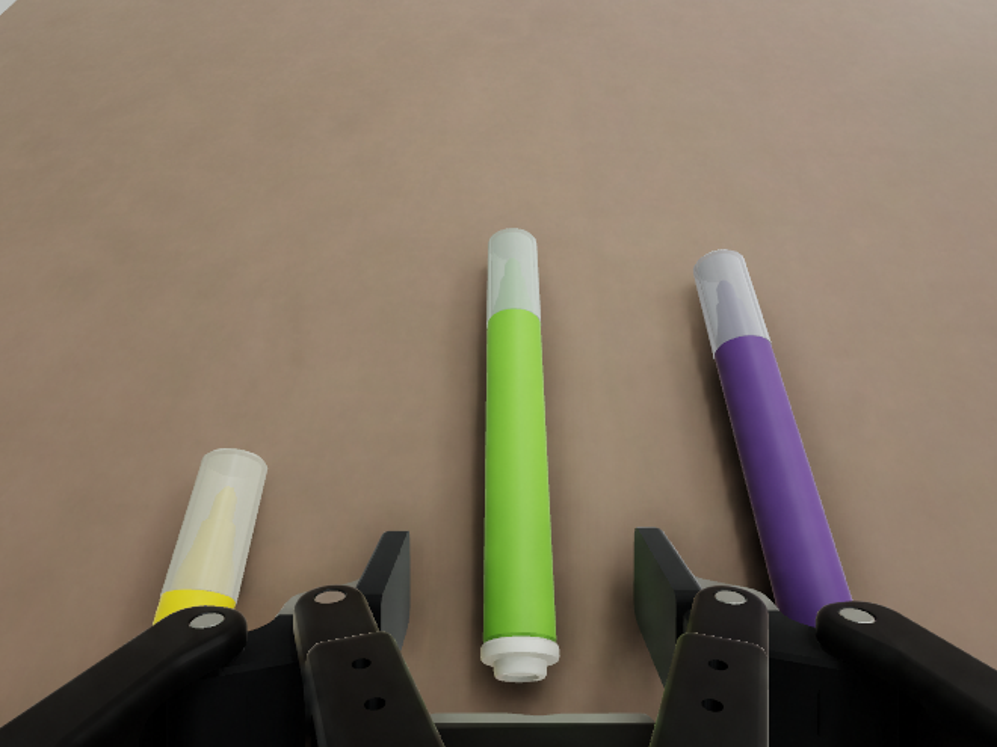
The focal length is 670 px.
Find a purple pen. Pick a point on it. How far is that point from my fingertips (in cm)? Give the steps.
Where the fingertips would meet: at (521, 563), depth ≈ 16.1 cm
Purple pen: at (801, 539), depth ≈ 15.2 cm
Ahead = object depth - fingertip depth = 15.2 - 16.1 = -0.9 cm
Right of the fingertips ≈ 6.3 cm
Down from the fingertips ≈ -0.9 cm
Straight-line distance = √(ahead² + right² + down²) = √((-0.9)² + 6.3² + (-0.9)²) = 6.4 cm
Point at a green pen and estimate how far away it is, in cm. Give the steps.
Pixel: (518, 358)
Edge pixels: (519, 309), (519, 682)
Size in the image = 682 - 309 = 373 px
Physical size ≈ 9.4 cm
Distance = focal length × physical size / size in the image = 670 × 9.4 / 373 = 16.9 cm
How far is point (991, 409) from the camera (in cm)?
19.2
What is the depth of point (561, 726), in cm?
8.3
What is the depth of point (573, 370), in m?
0.201
